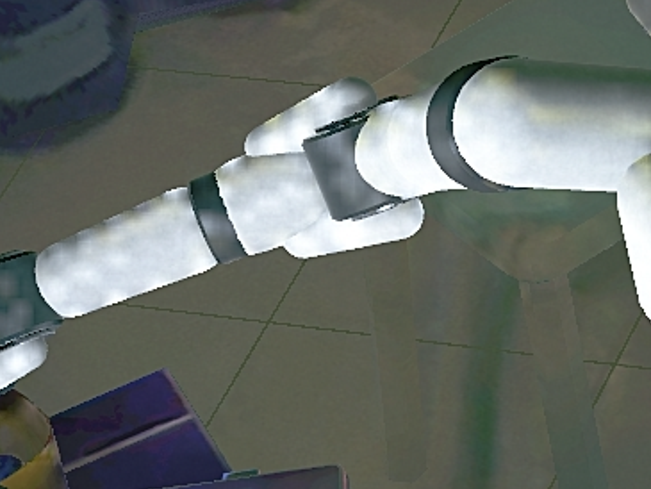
The vector from the point at (63, 40) to the stool located at (496, 225) has a length of 1.10m.
From the viewpoint of this photo, the stool located at (496, 225) is 4.71m away.
The point at (86, 284) and the point at (575, 443) are 1.12m apart.
The point at (63, 40) sits deeper in the scene than the point at (575, 443), by 0.90m.
The point at (56, 277) sits 3.75m from the camera.
